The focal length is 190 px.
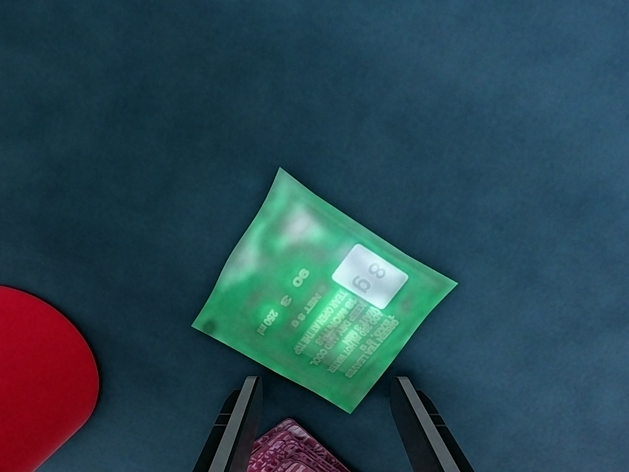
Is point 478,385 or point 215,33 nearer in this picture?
point 215,33

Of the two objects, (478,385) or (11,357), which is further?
(478,385)

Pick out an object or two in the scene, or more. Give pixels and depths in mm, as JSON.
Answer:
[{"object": "green packet", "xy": [344, 290], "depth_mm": 86}]

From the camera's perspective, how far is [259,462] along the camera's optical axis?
102 millimetres

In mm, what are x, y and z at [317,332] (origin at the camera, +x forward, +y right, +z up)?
(89, 2, -46)

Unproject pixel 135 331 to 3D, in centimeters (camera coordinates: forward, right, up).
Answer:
(9.9, -9.6, -5.1)

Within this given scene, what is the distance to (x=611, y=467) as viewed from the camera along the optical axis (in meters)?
0.111

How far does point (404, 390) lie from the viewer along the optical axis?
8.6cm

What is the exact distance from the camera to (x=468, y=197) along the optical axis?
88 mm

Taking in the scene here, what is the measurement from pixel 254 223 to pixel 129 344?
0.099 m

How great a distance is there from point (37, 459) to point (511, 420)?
240mm

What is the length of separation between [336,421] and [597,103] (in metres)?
0.201

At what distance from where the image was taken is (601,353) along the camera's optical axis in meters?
0.100

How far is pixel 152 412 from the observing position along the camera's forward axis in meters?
0.107

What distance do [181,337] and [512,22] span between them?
0.212 meters

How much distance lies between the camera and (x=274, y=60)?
8.0cm

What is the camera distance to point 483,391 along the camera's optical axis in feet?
0.340
